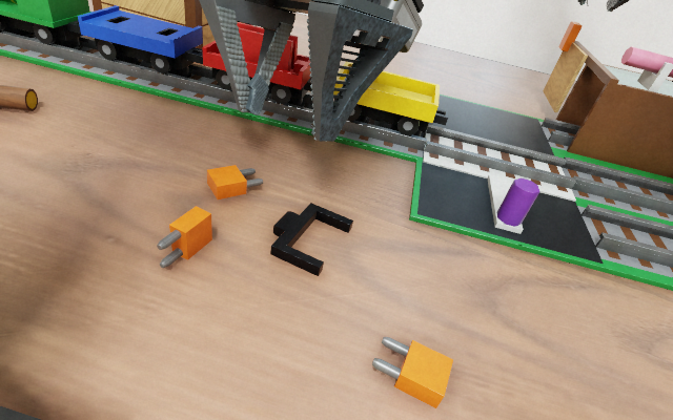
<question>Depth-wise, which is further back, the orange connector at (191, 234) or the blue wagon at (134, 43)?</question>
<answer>The blue wagon</answer>
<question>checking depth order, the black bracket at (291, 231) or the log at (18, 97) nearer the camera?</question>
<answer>The black bracket</answer>
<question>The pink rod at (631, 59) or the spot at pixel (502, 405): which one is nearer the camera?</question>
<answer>The spot at pixel (502, 405)</answer>
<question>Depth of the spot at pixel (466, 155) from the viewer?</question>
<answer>About 379 mm</answer>
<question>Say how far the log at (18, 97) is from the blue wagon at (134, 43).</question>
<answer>About 109 mm</answer>
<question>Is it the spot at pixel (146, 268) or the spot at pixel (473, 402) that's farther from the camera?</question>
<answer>The spot at pixel (146, 268)</answer>
